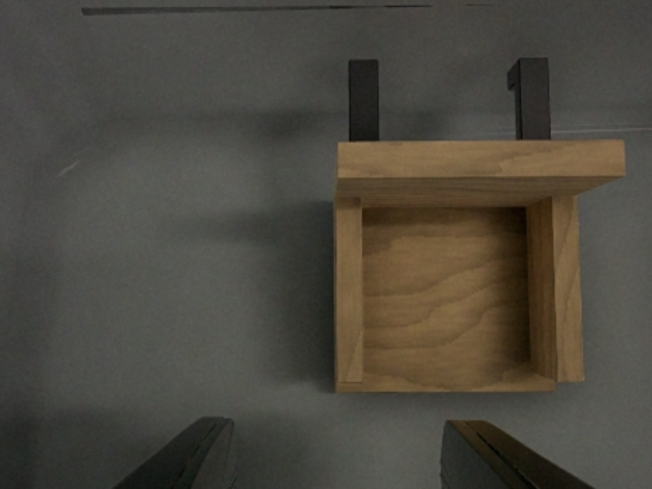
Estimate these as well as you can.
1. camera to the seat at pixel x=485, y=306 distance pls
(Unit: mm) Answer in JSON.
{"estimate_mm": 152}
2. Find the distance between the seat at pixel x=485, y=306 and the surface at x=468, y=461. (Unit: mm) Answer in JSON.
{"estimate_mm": 61}
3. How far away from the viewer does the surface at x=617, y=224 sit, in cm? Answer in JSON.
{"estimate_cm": 17.3}
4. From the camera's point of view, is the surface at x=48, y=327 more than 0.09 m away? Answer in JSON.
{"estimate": true}
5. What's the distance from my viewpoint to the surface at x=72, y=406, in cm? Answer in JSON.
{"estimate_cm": 15.7}
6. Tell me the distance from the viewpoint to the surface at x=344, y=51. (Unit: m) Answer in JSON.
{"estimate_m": 0.161}
